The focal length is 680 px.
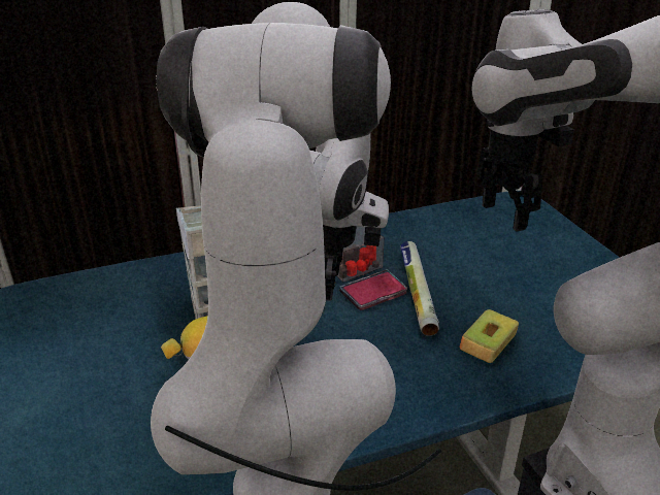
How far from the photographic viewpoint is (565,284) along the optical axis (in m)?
0.852

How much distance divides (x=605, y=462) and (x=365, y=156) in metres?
0.562

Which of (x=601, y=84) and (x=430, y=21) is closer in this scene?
(x=601, y=84)

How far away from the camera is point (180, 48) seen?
61.1 centimetres

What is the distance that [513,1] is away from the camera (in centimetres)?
166.9

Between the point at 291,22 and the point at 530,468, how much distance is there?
2.513 feet

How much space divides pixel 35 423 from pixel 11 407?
0.211ft

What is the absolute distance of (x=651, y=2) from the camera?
1619 millimetres

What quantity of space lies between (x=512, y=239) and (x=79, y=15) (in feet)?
3.714

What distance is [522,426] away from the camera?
181.0cm

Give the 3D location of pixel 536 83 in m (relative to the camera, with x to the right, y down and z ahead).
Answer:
(0.253, -0.202, 0.836)

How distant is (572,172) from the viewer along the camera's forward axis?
6.128 feet

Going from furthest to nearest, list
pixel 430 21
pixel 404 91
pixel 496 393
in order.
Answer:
1. pixel 404 91
2. pixel 430 21
3. pixel 496 393

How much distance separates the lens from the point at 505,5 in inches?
66.19

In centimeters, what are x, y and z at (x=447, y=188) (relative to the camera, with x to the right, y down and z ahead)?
(34.1, -17.3, 198.8)

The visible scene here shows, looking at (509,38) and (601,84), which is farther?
(509,38)

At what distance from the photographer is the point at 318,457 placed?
0.704m
